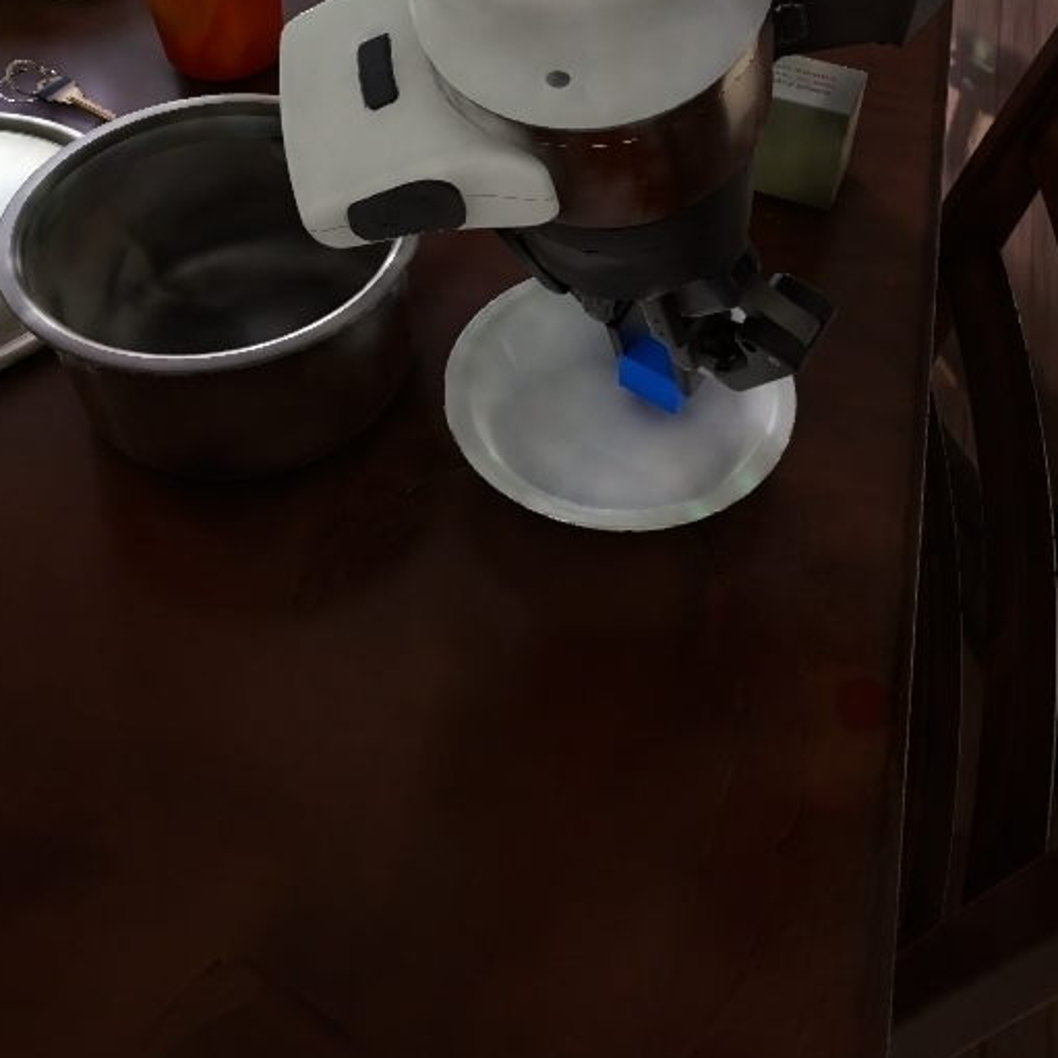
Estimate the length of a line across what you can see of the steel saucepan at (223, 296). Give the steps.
Actual span ≈ 16.1 cm
Edge pixels: (69, 143), (359, 432)
Span in the image = √((359 − 69)² + (432 − 143)²) = 409 px
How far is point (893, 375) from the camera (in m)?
0.544
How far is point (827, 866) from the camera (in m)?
0.404
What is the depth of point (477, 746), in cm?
42.5
